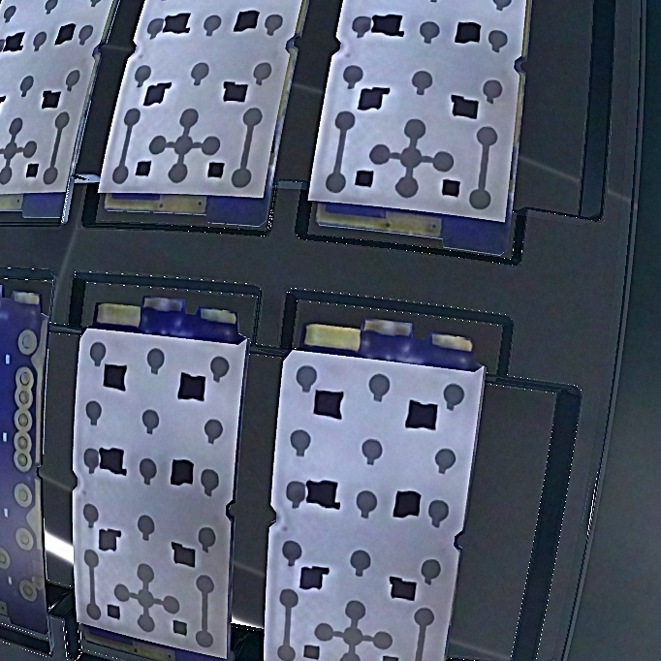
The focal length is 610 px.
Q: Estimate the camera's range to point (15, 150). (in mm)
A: 150 mm.
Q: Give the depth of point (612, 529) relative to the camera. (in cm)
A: 13.4 cm.
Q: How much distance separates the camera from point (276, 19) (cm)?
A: 13.9 cm.
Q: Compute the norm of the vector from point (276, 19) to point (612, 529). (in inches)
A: 6.0 in.
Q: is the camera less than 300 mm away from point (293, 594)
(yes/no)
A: Yes.
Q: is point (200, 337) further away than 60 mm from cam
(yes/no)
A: Yes.
